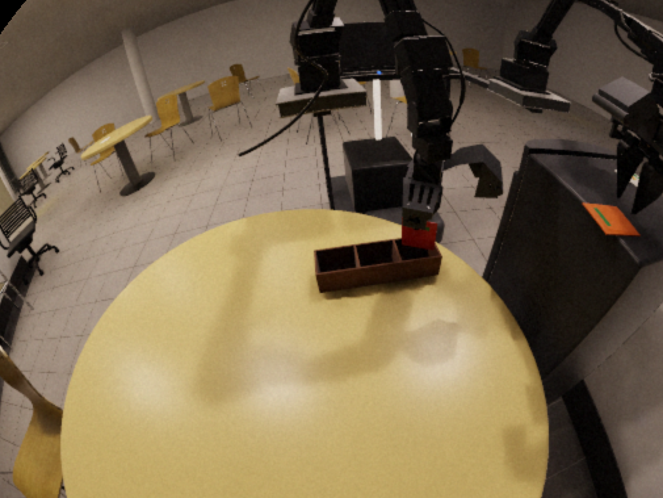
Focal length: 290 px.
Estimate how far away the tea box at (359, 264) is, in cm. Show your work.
Actual size ≈ 25.4 cm
Edge pixels: (315, 271), (441, 253)
Size in the image = √((441 - 315)² + (271 - 253)²) = 127 px
Depth = focal length · actual size / size in the image = 290 · 25.4 / 127 = 58.0 cm
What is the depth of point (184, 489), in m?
0.32
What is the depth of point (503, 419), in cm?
36.9
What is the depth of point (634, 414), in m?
0.58
